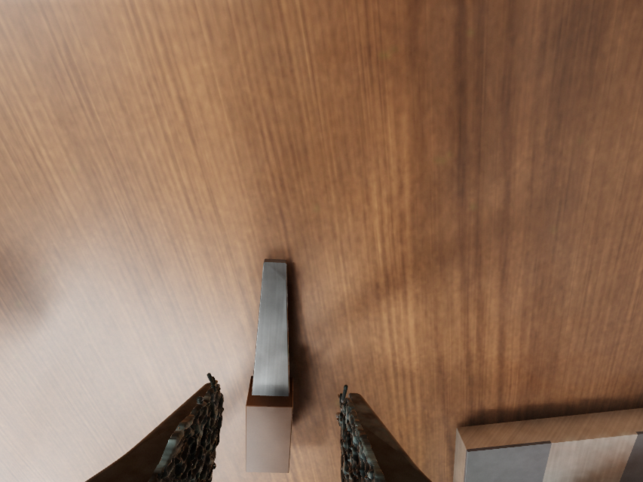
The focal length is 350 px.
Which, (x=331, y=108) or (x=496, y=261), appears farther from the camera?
(x=496, y=261)

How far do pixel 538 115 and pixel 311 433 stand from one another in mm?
131

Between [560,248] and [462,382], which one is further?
[462,382]

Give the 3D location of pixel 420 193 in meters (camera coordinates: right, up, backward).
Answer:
(0.027, 0.013, -0.098)

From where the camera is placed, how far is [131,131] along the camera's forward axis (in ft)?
0.28

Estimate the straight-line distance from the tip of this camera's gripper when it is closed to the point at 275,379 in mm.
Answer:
21

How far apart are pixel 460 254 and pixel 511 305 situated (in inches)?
1.08

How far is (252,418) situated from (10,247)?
0.09 m

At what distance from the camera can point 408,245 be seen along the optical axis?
0.10 m

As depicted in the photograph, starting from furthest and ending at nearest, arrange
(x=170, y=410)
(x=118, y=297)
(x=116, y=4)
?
(x=170, y=410) → (x=118, y=297) → (x=116, y=4)

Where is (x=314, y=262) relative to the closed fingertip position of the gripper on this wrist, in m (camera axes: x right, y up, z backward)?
(0.008, 0.038, -0.014)

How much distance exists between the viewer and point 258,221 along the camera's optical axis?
9.9 cm

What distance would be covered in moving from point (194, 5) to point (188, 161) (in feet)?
0.12

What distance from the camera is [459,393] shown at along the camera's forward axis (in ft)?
0.43

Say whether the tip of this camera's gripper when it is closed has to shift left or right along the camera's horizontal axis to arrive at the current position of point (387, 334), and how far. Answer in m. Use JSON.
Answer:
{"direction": "right", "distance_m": 0.032}

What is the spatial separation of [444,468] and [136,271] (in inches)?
5.80

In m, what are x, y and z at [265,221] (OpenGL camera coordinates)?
(-0.016, 0.005, -0.099)

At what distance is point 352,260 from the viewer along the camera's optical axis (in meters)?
0.11

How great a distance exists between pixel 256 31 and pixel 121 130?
0.137 feet

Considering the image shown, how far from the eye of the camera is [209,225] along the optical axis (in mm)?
98

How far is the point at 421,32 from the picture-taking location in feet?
0.27

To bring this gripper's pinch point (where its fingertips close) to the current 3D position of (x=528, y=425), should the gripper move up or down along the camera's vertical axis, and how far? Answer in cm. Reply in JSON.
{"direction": "down", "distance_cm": 2.6}

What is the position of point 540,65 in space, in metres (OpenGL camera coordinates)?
(0.052, 0.042, -0.087)

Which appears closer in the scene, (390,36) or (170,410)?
(390,36)

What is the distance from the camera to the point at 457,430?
0.14 m

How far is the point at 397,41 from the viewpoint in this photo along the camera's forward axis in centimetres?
8.2

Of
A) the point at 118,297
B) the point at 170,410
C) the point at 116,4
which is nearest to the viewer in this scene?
the point at 116,4
